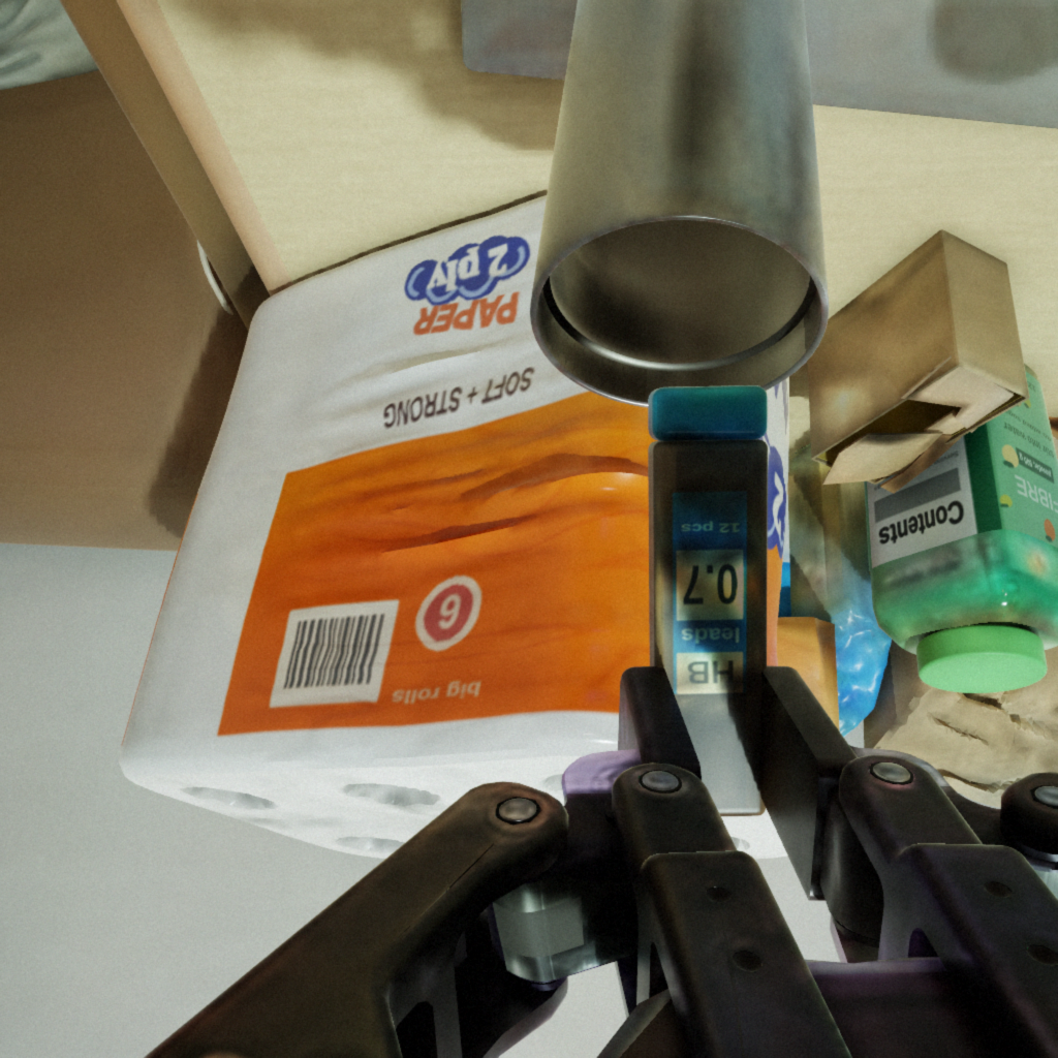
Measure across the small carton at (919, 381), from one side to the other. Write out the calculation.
True span ≈ 9.9 cm
Edge pixels: (858, 294), (959, 437)
Span in the image = √((959 − 858)² + (437 − 294)²) = 175 px
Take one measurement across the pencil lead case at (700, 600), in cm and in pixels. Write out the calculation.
True span ≈ 2.0 cm
Edge pixels: (648, 600), (766, 600)
Span in the image = 766 − 648 = 118 px
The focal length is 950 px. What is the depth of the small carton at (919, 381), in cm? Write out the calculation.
Depth = focal length × true span / span in the image = 950 × 9.9 / 175 = 53.7 cm
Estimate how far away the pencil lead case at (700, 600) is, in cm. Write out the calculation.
Depth = focal length × true span / span in the image = 950 × 2.0 / 118 = 16.1 cm
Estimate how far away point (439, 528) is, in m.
0.425
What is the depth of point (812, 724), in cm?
14.2
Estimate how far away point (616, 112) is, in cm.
25.0
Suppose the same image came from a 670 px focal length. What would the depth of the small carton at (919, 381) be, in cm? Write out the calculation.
Depth = focal length × true span / span in the image = 670 × 9.9 / 175 = 37.9 cm
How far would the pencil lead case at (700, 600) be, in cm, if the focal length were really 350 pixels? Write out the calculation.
Depth = focal length × true span / span in the image = 350 × 2.0 / 118 = 5.9 cm
